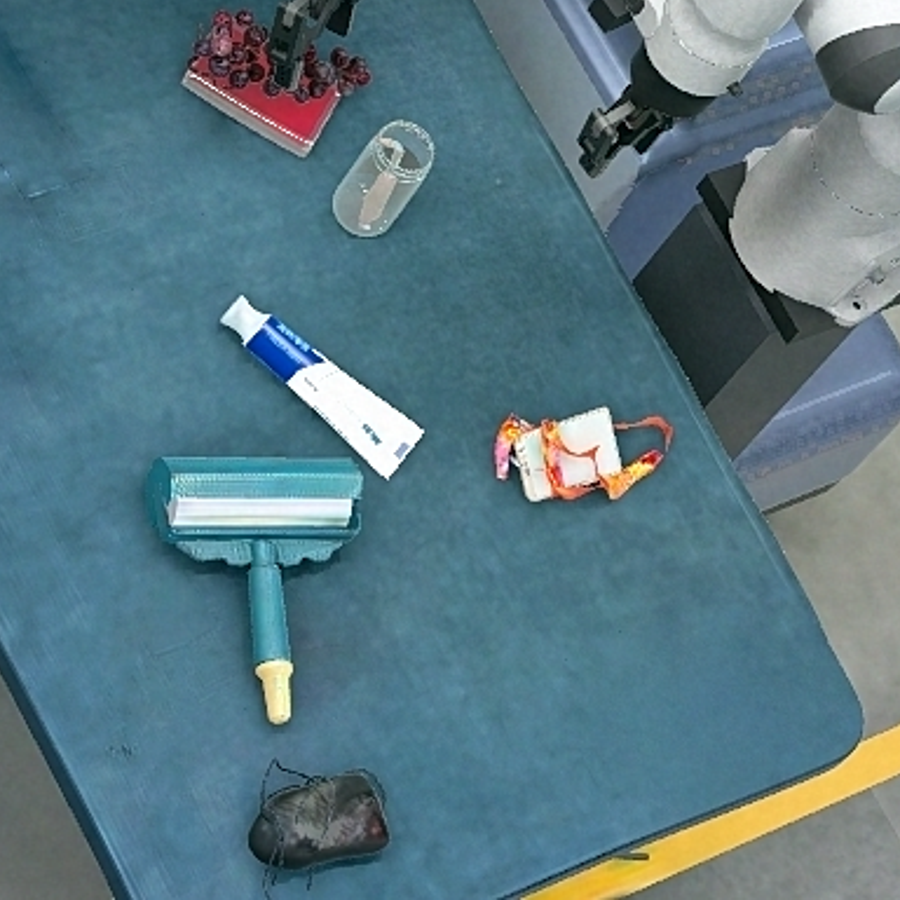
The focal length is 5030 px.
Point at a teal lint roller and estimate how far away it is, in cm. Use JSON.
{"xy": [266, 521], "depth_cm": 417.9}
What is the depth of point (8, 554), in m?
4.110
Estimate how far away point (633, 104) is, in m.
4.059
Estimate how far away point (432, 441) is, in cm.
432.2
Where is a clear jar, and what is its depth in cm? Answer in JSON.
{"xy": [383, 191], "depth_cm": 432.5}
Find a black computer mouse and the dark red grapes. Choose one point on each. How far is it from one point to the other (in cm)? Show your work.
Black computer mouse: pixel (326, 830), depth ≈ 406.1 cm
Dark red grapes: pixel (249, 50), depth ≈ 438.1 cm
Offset across the image ≈ 65.6 cm
Depth offset = 438.1 - 406.1 = 32.0 cm
Straight-line distance = sqrt(offset across the image^2 + depth offset^2) = sqrt(65.6^2 + 32.0^2) = 73.0 cm
